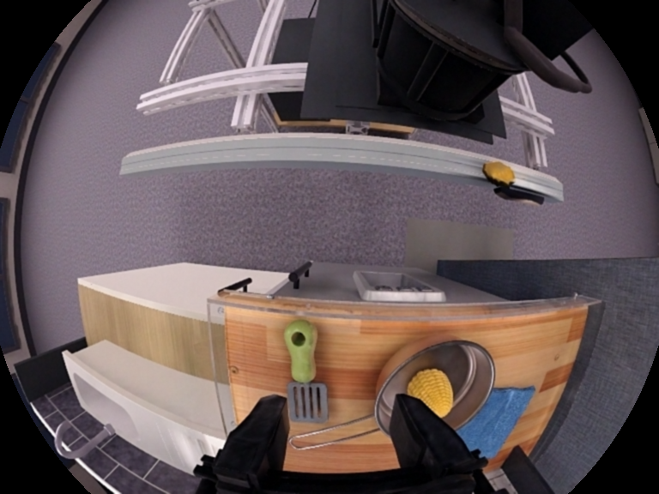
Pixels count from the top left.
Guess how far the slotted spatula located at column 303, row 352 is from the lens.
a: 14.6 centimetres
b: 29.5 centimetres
a: 14.6 centimetres
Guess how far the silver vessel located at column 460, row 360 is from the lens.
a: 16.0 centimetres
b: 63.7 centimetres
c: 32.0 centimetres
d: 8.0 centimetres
a: 16.0 centimetres
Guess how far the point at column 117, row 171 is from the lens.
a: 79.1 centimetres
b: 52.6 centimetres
a: 79.1 centimetres
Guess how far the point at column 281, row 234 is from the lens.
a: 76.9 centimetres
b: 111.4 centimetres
a: 76.9 centimetres
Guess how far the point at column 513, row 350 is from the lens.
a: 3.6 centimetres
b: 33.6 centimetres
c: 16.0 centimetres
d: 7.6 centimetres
c: 16.0 centimetres
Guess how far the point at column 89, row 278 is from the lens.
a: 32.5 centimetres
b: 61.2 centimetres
a: 32.5 centimetres
